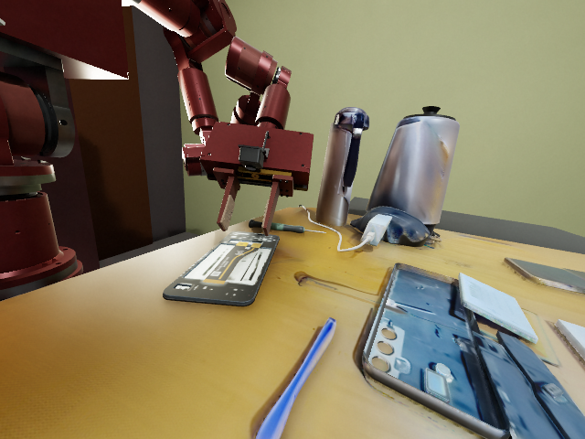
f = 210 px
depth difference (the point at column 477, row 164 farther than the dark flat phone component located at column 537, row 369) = 121 cm
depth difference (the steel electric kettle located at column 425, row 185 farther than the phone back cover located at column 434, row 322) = 18 cm
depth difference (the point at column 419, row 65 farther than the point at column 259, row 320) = 119 cm
